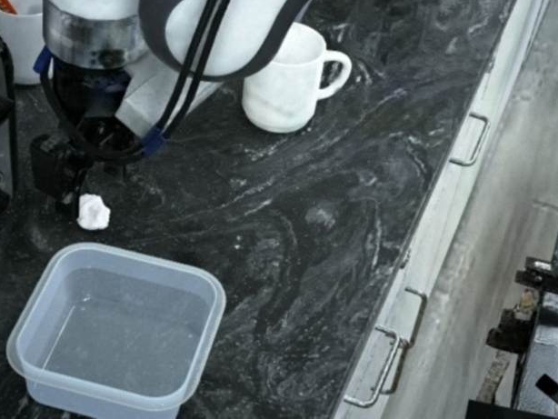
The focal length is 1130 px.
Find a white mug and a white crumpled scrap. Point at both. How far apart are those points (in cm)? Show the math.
White mug: pixel (296, 94), depth ≈ 112.5 cm
White crumpled scrap: pixel (95, 213), depth ≈ 103.7 cm
Difference across the image ≈ 22.3 cm
Depth difference = 112.5 - 103.7 = 8.8 cm
Straight-line distance = sqrt(difference across the image^2 + depth difference^2) = sqrt(22.3^2 + 8.8^2) = 24.0 cm
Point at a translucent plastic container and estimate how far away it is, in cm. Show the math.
Location: (107, 322)
Edges: (22, 310), (207, 359)
Size in the image = sqrt((207 - 22)^2 + (359 - 310)^2) = 191 px
Real size ≈ 15.0 cm
Distance from the camera = focal length * real size / size in the image = 1130 * 15.0 / 191 = 88.7 cm
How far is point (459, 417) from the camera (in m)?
2.010
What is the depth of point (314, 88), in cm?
113.8
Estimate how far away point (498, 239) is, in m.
2.360
